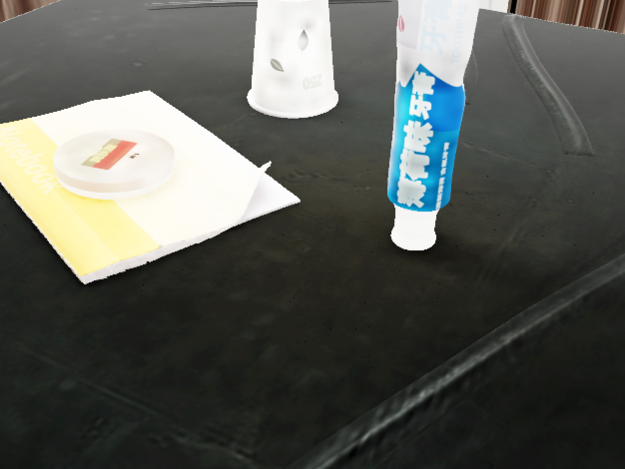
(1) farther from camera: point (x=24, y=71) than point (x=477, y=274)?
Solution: yep
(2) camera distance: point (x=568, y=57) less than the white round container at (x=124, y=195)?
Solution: nope
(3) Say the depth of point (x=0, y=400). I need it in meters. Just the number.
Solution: 0.353
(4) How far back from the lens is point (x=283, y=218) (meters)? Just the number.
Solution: 0.484
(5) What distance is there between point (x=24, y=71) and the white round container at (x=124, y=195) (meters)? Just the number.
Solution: 0.261
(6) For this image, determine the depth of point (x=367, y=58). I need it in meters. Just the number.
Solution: 0.710
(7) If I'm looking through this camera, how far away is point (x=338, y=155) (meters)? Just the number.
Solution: 0.554
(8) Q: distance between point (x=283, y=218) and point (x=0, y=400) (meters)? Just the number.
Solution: 0.201
